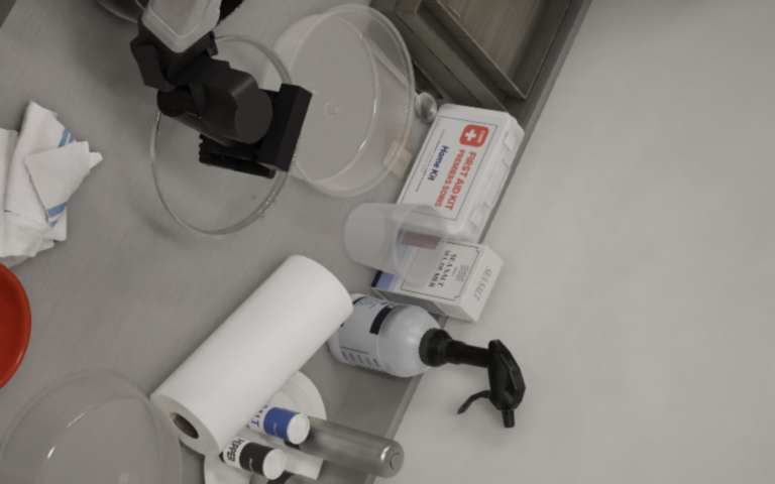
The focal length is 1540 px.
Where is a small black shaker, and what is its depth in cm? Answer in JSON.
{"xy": [239, 450], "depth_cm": 203.2}
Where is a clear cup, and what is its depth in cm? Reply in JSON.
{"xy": [412, 239], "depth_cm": 221.7}
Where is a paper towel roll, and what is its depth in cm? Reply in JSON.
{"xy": [293, 311], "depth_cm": 200.4}
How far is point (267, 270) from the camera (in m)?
2.082
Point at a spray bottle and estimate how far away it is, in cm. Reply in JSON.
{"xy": [406, 340], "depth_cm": 209.9}
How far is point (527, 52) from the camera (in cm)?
234.6
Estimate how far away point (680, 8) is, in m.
2.279
